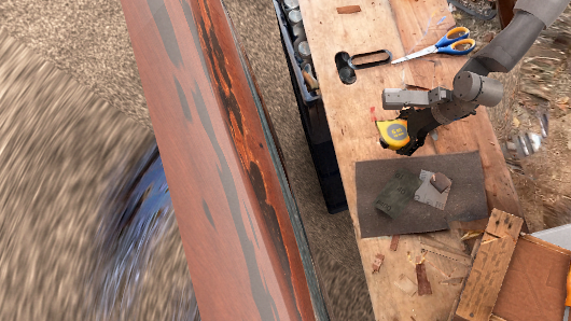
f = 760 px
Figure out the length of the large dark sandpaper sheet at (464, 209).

around 0.28 m

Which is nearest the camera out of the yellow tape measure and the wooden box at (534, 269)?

The wooden box is closer.

